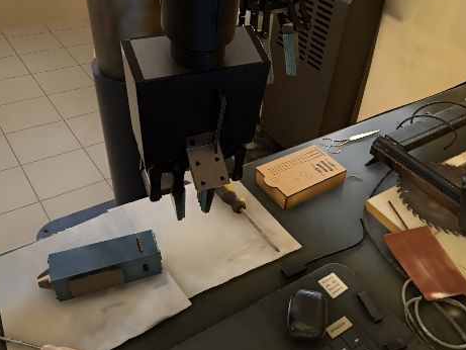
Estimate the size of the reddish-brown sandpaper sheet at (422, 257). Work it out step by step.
Real size ≈ 11.5 cm
Endpoints: (403, 230), (450, 296)
Apparent size = √((450 − 403)² + (296 − 230)²) = 81 px
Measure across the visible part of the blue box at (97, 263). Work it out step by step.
Real size ≈ 5.9 cm
Endpoints: (93, 243), (104, 290)
Apparent size = √((104 − 93)² + (290 − 243)²) = 48 px
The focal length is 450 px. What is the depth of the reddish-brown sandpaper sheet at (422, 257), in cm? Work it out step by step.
Distance = focal length × real size ÷ apparent size = 450 × 11.5 ÷ 81 = 63.9 cm
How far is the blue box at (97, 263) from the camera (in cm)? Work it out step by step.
Distance = focal length × real size ÷ apparent size = 450 × 5.9 ÷ 48 = 55.3 cm
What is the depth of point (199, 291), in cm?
56.7
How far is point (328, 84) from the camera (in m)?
1.580
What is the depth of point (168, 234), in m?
0.638
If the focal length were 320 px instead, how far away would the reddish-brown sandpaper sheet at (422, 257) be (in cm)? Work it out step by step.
Distance = focal length × real size ÷ apparent size = 320 × 11.5 ÷ 81 = 45.4 cm
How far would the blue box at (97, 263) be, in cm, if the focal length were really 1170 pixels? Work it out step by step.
Distance = focal length × real size ÷ apparent size = 1170 × 5.9 ÷ 48 = 143.8 cm
